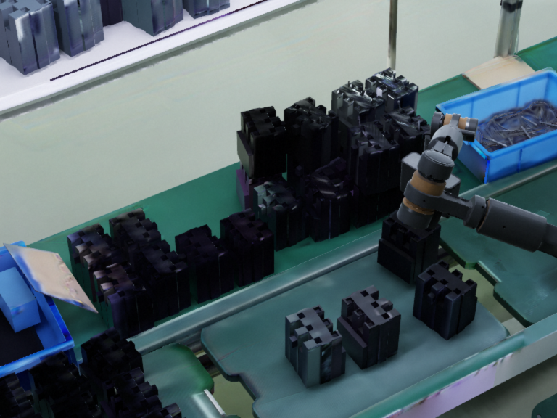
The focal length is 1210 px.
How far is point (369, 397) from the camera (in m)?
2.565
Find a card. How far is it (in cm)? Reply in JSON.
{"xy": [50, 268], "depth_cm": 268.7}
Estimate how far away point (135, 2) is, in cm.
235.0
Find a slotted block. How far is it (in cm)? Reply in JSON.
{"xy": [441, 301], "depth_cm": 265.2}
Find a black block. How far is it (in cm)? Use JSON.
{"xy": [378, 339], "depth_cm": 258.0}
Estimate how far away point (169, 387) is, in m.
2.579
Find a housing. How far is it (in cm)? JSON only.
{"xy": [113, 294], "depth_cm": 260.0}
